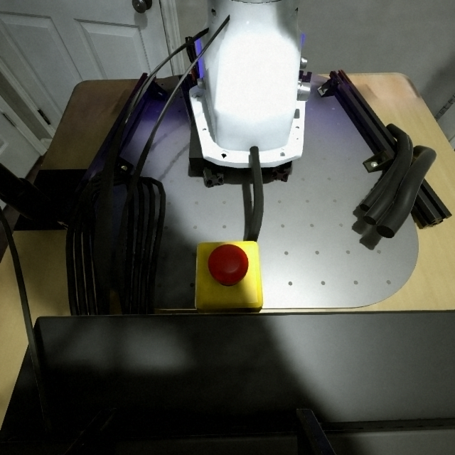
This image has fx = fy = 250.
To face the emergency stop button at <236, 279> head-on, the hand should translate eighteen millimetres right and sixty-seven millimetres up.
The forward offset of point <407, 270> from the gripper's fingertips along the approach axis is one hundred seventy-six millimetres.
The side-to-side move that centers the gripper on point <407, 270> is two hundred thirty-eight millimetres right.
Seen from the camera, the emergency stop button at <236, 279> lies at a depth of two hundred twenty-four millimetres.
To aim the arm at point <260, 422>, jog it thirty-five millimetres right and thirty-four millimetres down.
The in-plane displacement between the gripper axis and point <200, 241> amounts to twenty-five millimetres left and one hundred eleven millimetres up.
Along the tool axis, point <260, 422> sits beyond the tool tip by fifty-seven millimetres.
Along the tool axis, point <200, 241> sits beyond the tool tip by one hundred ninety-two millimetres.
